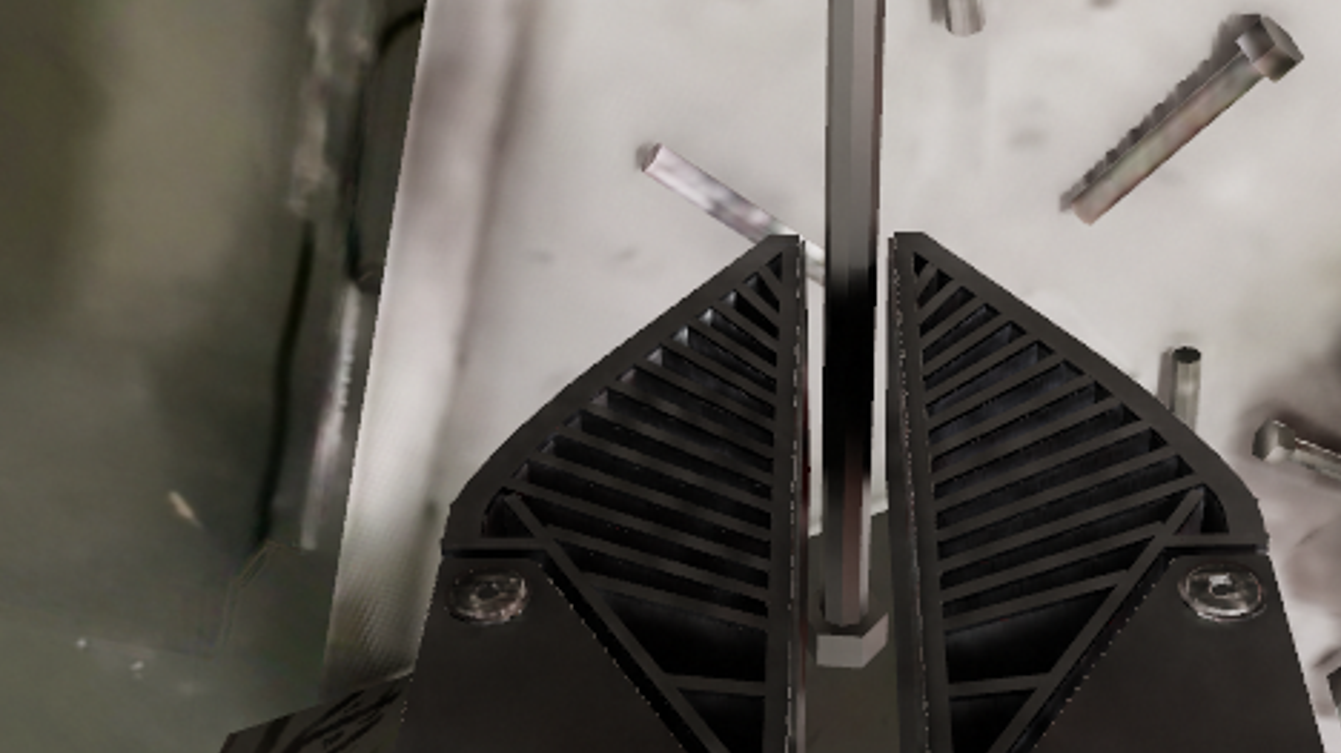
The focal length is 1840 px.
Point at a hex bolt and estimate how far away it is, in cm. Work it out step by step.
Position in the image: (1124, 176)
Endpoints: (1074, 212), (1289, 33)
Size in pixels = sqrt((1289 - 1074)**2 + (212 - 33)**2) = 280 px
True size ~ 3.7 cm
Depth = focal length * true size / size in pixels = 1840 * 3.7 / 280 = 24.3 cm
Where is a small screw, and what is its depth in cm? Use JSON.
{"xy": [1279, 439], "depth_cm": 27.2}
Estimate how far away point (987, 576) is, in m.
0.124
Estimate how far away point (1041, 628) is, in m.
0.123
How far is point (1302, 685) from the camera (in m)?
0.115
